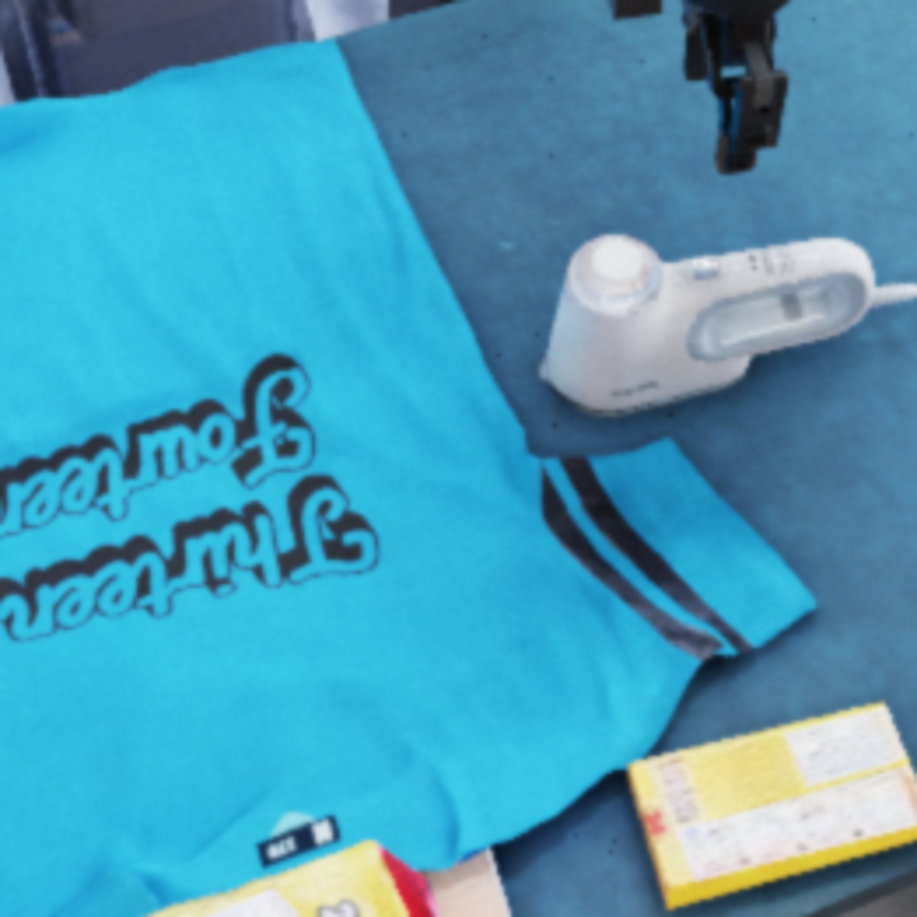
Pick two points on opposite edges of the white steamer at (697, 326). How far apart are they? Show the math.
Real size ≈ 18.2 cm
Edges: (553, 324), (843, 329)
Apparent size = √((843 - 553)² + (329 - 324)²) = 290 px
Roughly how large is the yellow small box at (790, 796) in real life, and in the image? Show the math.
Real size ≈ 15.0 cm
Edges: (648, 836), (909, 764)
Apparent size = √((909 - 648)² + (836 - 764)²) = 271 px
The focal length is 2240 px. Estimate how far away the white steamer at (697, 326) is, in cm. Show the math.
Depth = focal length · real size / apparent size = 2240 · 18.2 / 290 = 140.6 cm
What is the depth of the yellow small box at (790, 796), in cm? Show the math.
Depth = focal length · real size / apparent size = 2240 · 15.0 / 271 = 124.0 cm
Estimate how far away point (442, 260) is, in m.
1.463
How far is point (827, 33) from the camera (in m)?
1.601
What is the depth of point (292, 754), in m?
1.235
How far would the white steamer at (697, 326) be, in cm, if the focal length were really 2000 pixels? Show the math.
Depth = focal length · real size / apparent size = 2000 · 18.2 / 290 = 125.5 cm
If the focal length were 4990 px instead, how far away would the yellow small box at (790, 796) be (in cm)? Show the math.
Depth = focal length · real size / apparent size = 4990 · 15.0 / 271 = 276.2 cm
